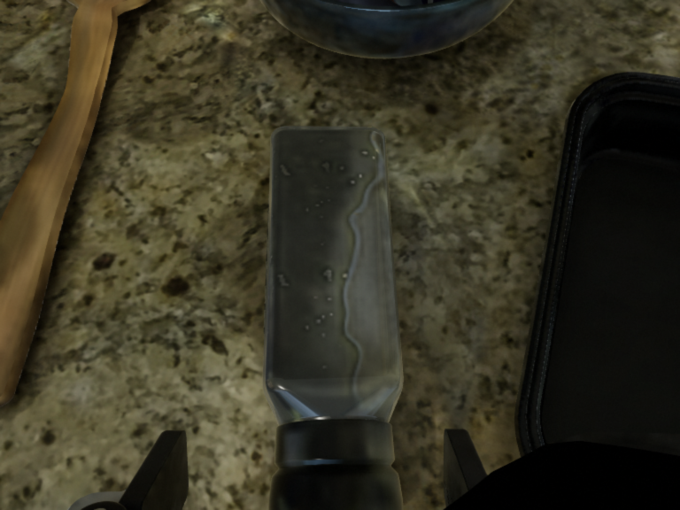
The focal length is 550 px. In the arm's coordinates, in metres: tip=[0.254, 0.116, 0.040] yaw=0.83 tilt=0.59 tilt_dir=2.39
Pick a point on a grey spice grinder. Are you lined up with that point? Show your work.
Grey spice grinder: at (345, 314)
Spot straight below the gripper: (319, 447)
Gap right in the image ≈ 0.009 m
Gap up in the image ≈ 0.049 m
Image right, in the arm's axes = (cos(yaw), sin(yaw)) = (cos(0.83), sin(0.83)) = (0.675, 0.738)
Image up, in the arm's axes = (-sin(yaw), cos(yaw)) = (-0.738, 0.675)
Move = gap right × image right + gap up × image up = 0.009 × (0.675, 0.738) + 0.049 × (-0.738, 0.675) = (-0.030, 0.040) m
Goal = tip + move = (0.254, 0.116) + (-0.030, 0.040) = (0.224, 0.156) m
Length of the move = √((-0.030)² + 0.040²) = 0.050 m
Lined up (within 0.02 m)? 0.050 ≥ 0.02, so no
